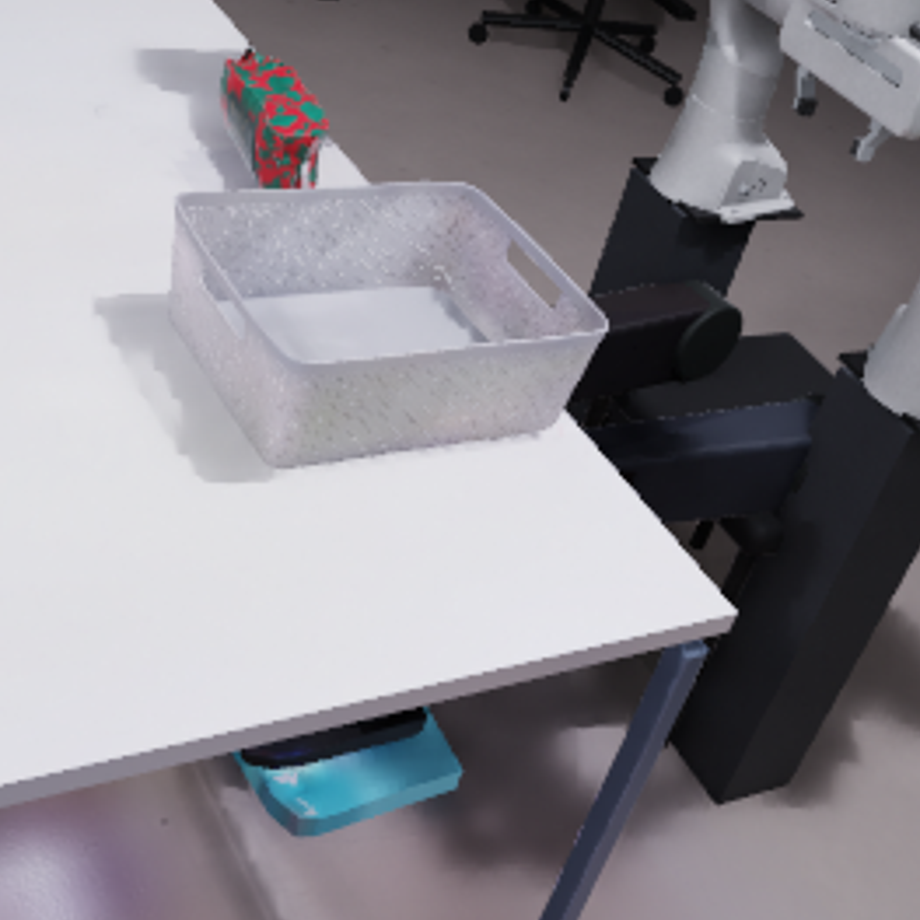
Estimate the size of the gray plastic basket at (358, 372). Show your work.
Real span ≈ 40.2 cm
Opposite edges: (178, 332), (600, 313)
Span in the image = √((600 − 178)² + (332 − 313)²) = 422 px
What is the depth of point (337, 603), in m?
1.205
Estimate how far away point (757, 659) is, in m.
2.074
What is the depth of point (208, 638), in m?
1.137
